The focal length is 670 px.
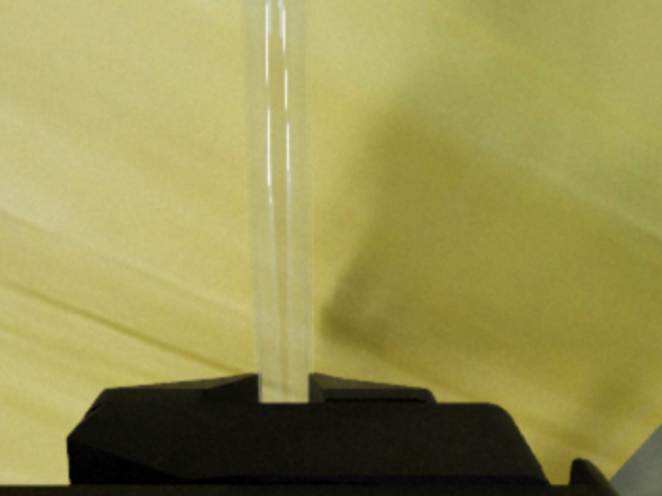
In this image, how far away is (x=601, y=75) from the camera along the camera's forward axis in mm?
185

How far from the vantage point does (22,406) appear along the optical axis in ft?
0.764

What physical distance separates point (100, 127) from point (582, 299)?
156mm

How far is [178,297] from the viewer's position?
0.214 meters

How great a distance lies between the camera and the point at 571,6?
17.9 centimetres

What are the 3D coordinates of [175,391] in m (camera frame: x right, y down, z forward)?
(-0.026, 0.024, 0.110)

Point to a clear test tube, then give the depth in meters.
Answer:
(276, 261), 0.156 meters

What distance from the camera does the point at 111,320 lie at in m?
0.218

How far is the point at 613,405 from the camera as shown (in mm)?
228

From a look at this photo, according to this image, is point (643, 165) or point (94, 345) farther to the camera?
point (94, 345)

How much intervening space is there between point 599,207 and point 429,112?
5.9 centimetres

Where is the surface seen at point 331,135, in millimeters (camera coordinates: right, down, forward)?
(0, -31, 193)

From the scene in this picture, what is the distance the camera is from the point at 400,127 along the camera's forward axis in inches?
7.54

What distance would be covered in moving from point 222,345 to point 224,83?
85 mm

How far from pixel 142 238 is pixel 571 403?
153 millimetres

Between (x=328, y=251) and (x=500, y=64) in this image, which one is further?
(x=328, y=251)

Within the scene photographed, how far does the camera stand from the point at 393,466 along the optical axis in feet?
0.299
